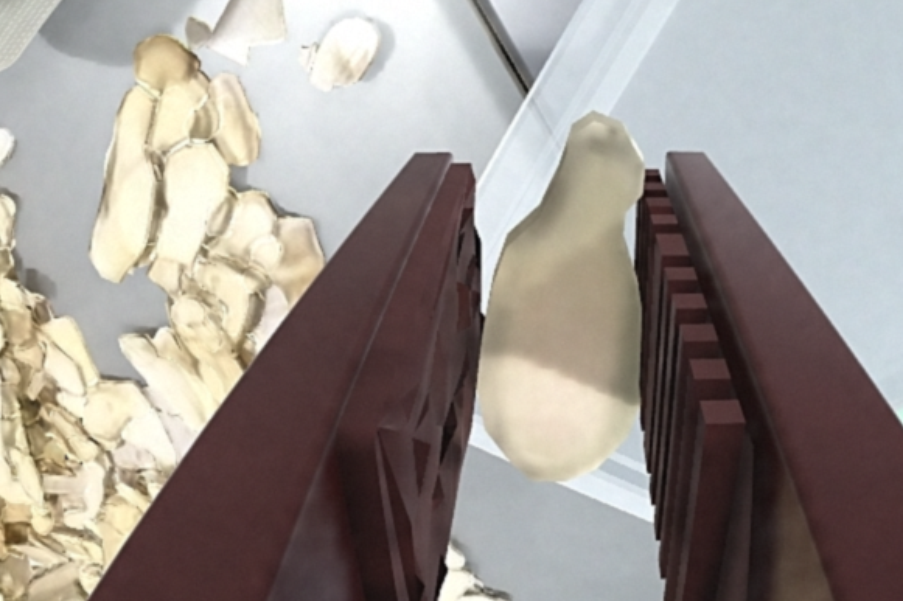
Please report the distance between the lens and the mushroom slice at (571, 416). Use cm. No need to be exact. Around 7 cm
